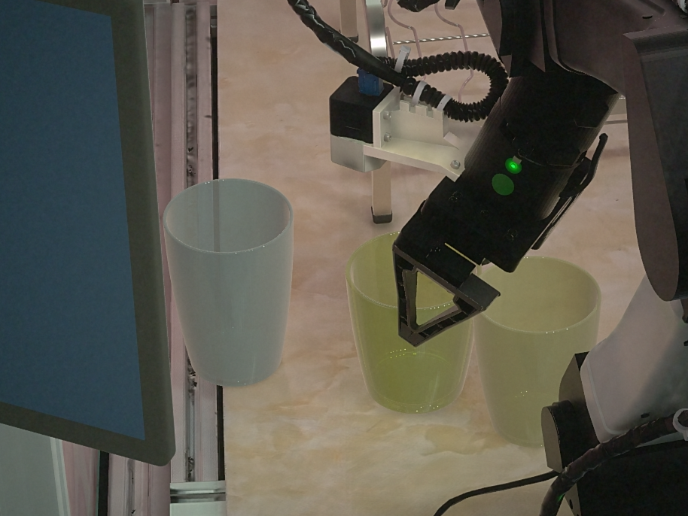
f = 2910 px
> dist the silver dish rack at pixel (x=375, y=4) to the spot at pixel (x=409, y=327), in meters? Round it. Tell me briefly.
Estimated: 0.3 m.
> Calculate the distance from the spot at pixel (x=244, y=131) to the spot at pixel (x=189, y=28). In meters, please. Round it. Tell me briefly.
Approximately 0.2 m.
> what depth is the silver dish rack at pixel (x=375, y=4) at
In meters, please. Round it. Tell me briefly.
Roughly 1.9 m.
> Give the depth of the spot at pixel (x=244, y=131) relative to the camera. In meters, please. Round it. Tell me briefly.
It's roughly 2.1 m from the lens.
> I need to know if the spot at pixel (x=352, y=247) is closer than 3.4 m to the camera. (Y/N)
Y.
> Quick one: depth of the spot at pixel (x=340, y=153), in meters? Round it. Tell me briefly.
Its depth is about 1.7 m.
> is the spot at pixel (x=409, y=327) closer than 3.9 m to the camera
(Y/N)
Y.
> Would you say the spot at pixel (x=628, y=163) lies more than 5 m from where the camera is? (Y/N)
N.
